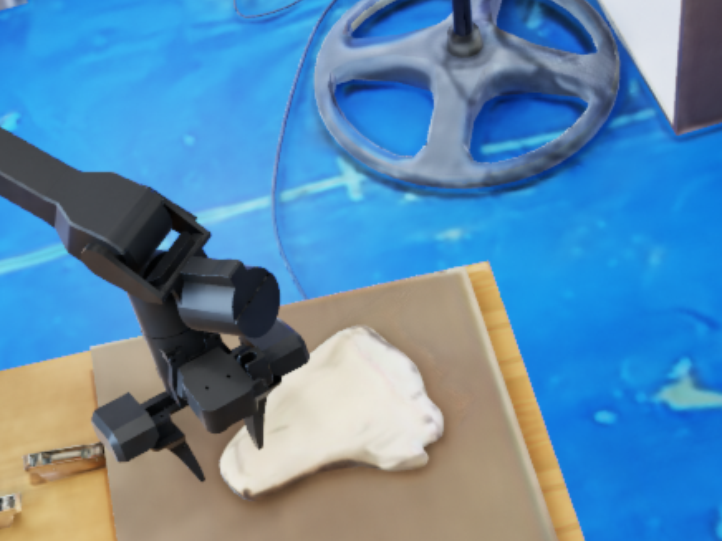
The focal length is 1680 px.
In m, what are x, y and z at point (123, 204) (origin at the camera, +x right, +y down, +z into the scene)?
(-0.188, -0.052, 1.329)

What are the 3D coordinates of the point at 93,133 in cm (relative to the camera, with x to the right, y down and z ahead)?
(-43.1, -22.2, 271.2)

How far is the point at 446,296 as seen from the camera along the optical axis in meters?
1.629

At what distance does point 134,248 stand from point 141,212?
3.1 cm

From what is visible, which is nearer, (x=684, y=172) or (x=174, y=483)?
(x=174, y=483)

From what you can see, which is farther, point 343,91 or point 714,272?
point 343,91

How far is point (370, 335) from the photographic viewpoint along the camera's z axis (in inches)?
62.64

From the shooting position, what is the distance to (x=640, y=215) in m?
2.494

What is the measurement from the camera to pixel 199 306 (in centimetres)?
133.0

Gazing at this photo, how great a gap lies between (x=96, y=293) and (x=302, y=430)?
3.432ft

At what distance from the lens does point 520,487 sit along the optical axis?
148.6 cm

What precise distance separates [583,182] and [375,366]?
3.489 ft

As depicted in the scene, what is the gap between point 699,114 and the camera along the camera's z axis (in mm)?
2557

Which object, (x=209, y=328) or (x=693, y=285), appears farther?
(x=693, y=285)

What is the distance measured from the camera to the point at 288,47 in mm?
2793

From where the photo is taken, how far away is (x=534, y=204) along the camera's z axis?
2.529 metres

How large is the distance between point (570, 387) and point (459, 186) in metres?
0.394
